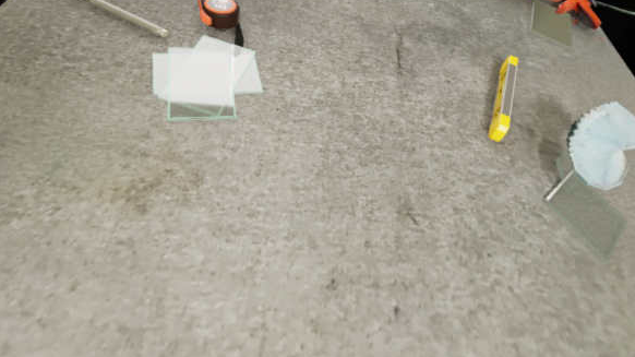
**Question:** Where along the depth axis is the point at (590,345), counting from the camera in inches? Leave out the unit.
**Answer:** 18.1

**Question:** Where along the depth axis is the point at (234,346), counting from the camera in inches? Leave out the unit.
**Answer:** 16.4

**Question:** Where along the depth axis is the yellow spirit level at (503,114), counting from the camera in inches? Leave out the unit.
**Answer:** 24.4

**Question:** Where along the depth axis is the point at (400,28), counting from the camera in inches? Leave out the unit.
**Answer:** 30.5

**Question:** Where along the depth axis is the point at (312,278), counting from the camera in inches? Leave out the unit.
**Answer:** 18.2

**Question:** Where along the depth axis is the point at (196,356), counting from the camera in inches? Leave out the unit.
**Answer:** 16.1

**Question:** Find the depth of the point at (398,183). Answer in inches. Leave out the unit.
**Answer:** 21.8

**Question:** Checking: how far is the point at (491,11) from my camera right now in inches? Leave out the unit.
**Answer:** 34.9

